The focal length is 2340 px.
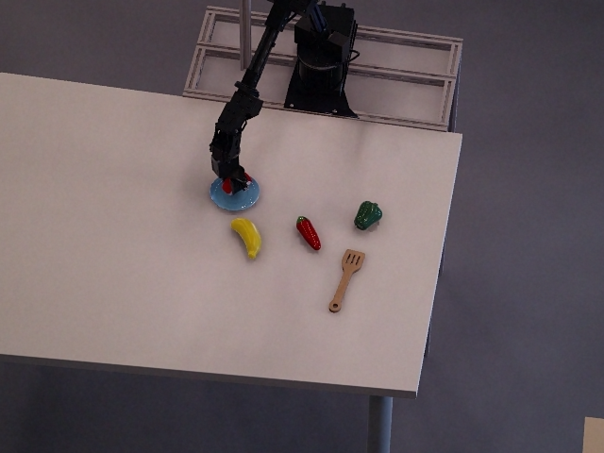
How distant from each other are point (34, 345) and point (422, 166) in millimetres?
828

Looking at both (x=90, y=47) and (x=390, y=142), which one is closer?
(x=390, y=142)

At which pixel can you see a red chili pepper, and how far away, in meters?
[309, 237], 4.332 meters

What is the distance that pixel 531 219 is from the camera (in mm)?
5348

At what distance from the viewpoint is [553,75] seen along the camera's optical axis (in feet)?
18.483

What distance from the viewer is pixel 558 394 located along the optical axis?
16.527ft

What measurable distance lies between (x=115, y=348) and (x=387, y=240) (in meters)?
0.553

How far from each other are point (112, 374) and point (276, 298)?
0.894 m

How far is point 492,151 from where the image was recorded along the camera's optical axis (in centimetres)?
547.9

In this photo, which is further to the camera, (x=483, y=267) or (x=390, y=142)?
(x=483, y=267)

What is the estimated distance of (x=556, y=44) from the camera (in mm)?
5700

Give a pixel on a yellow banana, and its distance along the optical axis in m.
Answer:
[247, 227], 4.333 m

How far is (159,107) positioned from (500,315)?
1.031 meters

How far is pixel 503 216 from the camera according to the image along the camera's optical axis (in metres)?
5.353

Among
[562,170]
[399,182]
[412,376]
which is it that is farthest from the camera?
[562,170]

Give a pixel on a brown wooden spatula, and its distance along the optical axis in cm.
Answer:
(343, 284), 428.2 cm

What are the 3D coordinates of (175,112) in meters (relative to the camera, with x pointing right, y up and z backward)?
(-0.247, 0.221, -4.558)

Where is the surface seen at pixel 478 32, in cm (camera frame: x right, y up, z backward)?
(43.0, 47.3, -572.4)

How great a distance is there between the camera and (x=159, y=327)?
422.5 cm

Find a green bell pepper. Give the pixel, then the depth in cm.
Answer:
(367, 209), 435.2 cm

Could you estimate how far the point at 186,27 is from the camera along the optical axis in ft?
18.794
